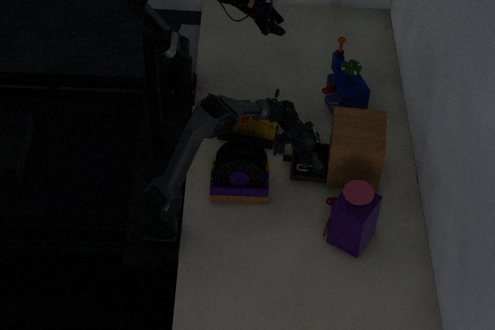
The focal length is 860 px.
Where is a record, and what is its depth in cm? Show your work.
Pixel: (243, 168)
Edge pixels: (213, 172), (264, 174)
Size in pixels = sqrt((264 - 213)^2 + (174 - 172)^2) = 51 px
True size: about 14.4 cm
Depth = focal length * true size / size in pixels = 860 * 14.4 / 51 = 242.8 cm
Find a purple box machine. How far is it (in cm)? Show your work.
Pixel: (358, 208)
Edge pixels: (325, 201), (375, 227)
Size in pixels = sqrt((375 - 325)^2 + (227 - 201)^2) = 56 px
True size: about 16.3 cm
Depth = focal length * true size / size in pixels = 860 * 16.3 / 56 = 250.3 cm
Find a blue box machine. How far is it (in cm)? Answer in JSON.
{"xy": [346, 93], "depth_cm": 266.2}
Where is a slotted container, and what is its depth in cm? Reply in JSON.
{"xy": [222, 194], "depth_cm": 247.7}
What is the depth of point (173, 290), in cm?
293.8
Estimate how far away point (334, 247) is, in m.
2.41
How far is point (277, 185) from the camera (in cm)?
255.5
